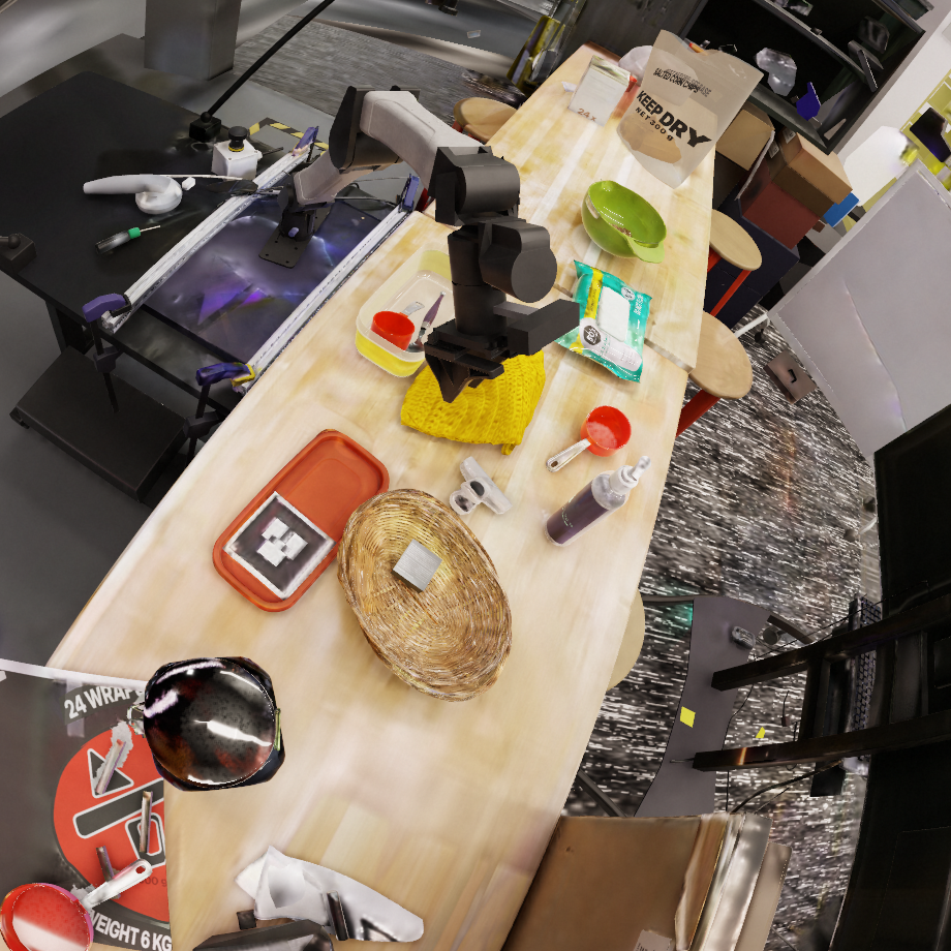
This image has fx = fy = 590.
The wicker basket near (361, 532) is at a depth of 632 millimetres.
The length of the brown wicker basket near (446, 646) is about 229 millimetres.
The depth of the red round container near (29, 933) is 319 millimetres.
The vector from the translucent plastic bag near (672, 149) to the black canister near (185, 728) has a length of 1571 millimetres.
